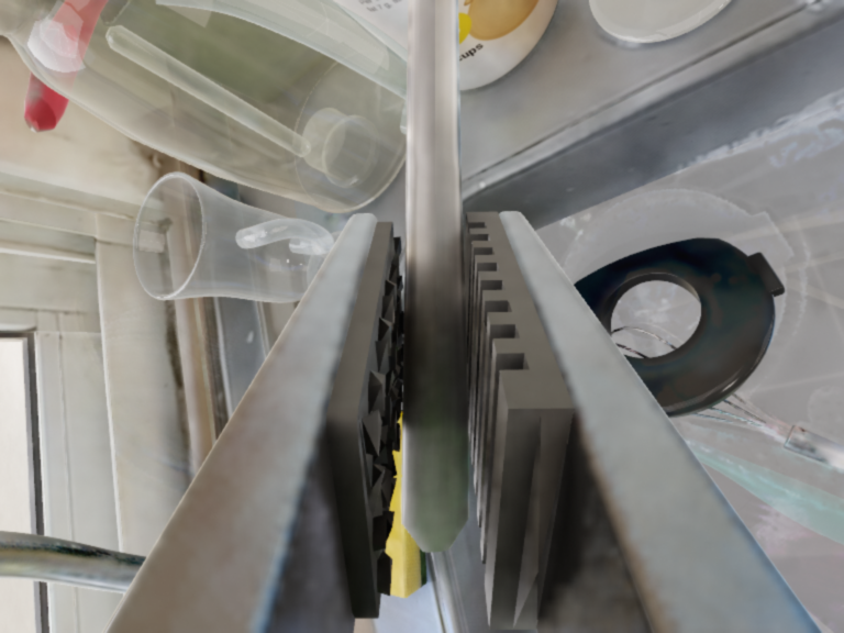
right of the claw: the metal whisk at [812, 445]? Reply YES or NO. YES
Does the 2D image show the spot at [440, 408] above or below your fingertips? below
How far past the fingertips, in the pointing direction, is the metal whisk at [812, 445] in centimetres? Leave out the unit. 13.8
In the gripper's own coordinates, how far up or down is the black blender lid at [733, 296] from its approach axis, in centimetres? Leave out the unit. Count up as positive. -9.5
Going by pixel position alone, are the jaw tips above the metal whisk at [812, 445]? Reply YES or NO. YES
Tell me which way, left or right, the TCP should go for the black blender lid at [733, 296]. right
